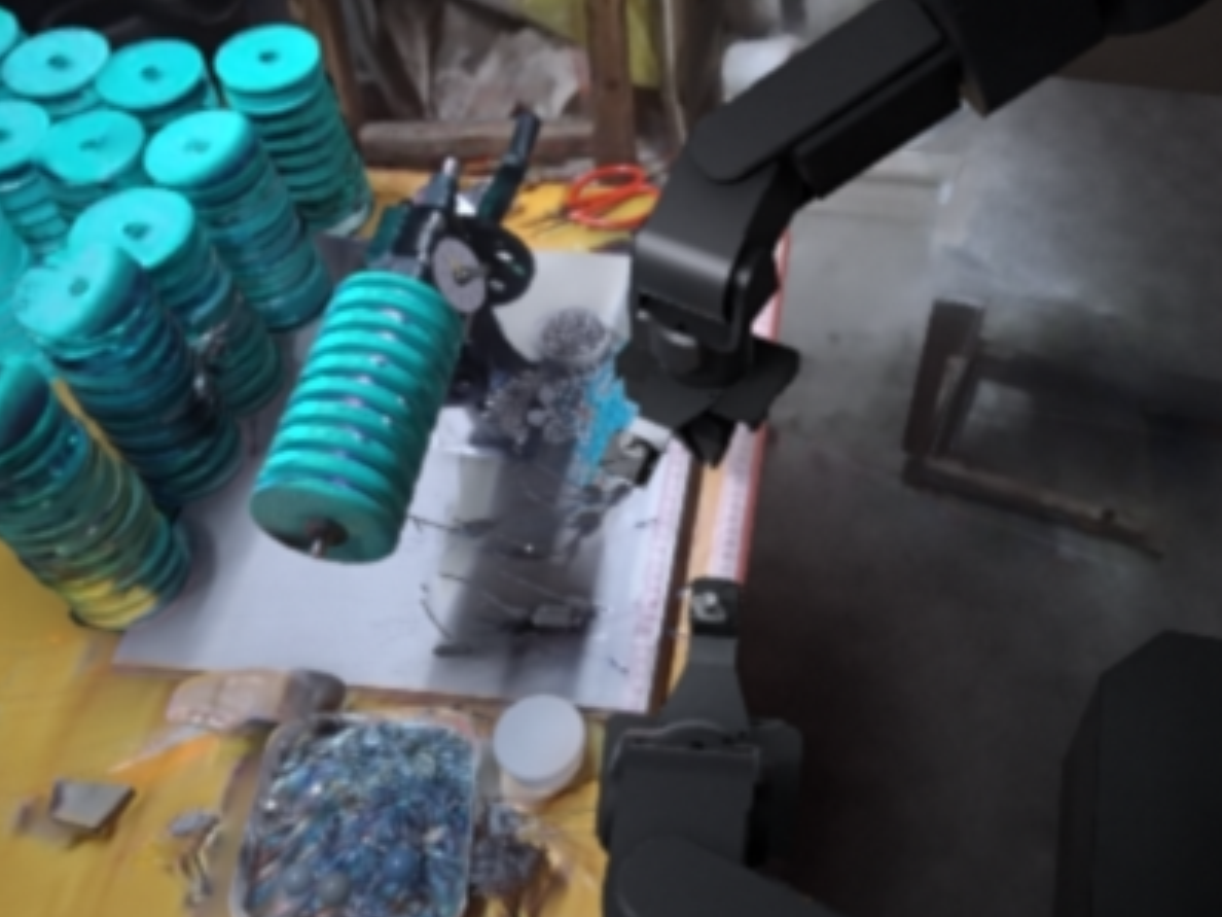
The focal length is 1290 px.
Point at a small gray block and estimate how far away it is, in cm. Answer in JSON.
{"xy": [97, 813], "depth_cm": 73.8}
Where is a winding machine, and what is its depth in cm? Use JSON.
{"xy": [353, 501], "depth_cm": 64.0}
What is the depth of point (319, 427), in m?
0.65
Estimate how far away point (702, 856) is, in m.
0.52
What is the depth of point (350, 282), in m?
0.72
